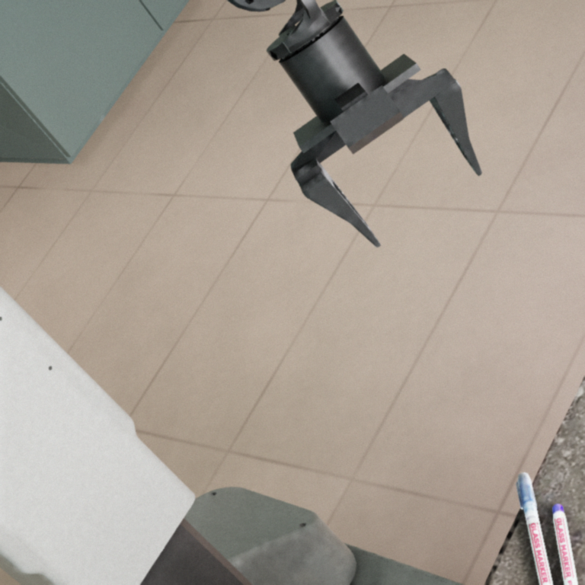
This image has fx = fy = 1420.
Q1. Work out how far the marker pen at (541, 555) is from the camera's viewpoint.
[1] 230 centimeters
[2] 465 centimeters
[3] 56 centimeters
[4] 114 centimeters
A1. 4

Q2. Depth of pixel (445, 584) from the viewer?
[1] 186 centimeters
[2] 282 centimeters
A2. 1

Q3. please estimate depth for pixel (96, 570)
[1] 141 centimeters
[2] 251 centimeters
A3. 1

